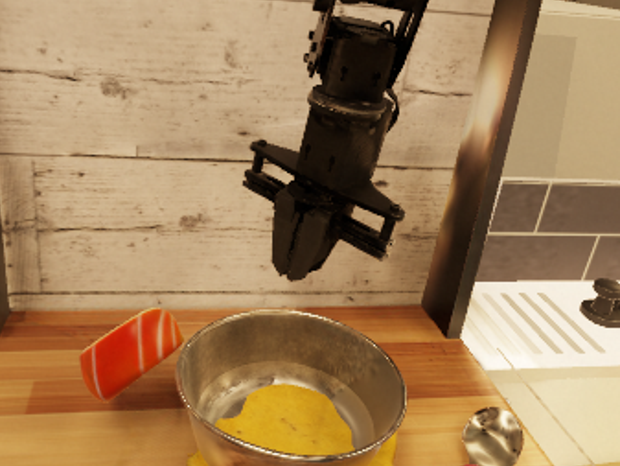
How far apart are the spot at (168, 317) and the silver metal container @ (264, 349) in real space, point to point? A rough figure will do.
roughly 8 cm
Which is farther away in this picture, the spot at (67, 454) or the silver metal container @ (264, 349)?
the silver metal container @ (264, 349)
What is the direct line distance between the spot at (300, 256) and the spot at (440, 354)? A rough figure will do.
roughly 16 cm
Please verify whether the lens is less than 16 cm from the spot at (192, 409). Yes or no?
no
What's farther from the viewpoint: the spot at (10, 413) or the spot at (440, 354)?
the spot at (440, 354)
camera to the spot at (300, 256) distance pls
A rough figure will do.
roughly 34 cm
Does the spot at (15, 430) sit beyond the 49 cm mark from the camera? Yes or no?
no
